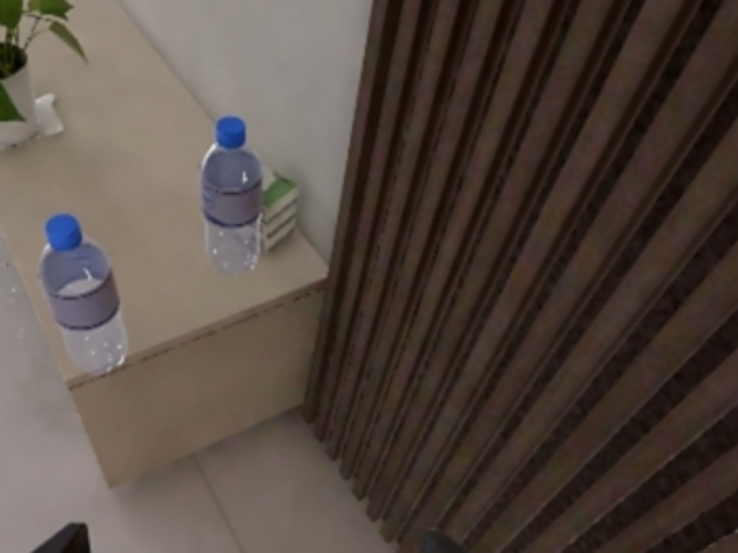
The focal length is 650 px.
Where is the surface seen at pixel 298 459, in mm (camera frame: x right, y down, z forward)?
(-107, 275, 934)

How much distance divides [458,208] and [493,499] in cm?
29.0

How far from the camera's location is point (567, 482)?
0.551m

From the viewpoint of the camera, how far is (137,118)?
96.5cm

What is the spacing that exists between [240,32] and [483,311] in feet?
1.540

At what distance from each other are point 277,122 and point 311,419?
43.6cm

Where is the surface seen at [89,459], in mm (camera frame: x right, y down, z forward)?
(-412, 271, 872)

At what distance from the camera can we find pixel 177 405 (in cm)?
80.1

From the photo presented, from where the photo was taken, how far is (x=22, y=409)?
0.908 m

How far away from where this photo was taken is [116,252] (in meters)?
0.779

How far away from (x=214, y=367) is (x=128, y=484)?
0.245 m

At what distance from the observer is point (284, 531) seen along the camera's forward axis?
0.856m

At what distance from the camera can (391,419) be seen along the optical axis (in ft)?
2.453

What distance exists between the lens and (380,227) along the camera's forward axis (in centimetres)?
66.3

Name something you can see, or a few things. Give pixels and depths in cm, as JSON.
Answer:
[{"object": "clear water bottle", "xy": [231, 248], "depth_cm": 73.4}]
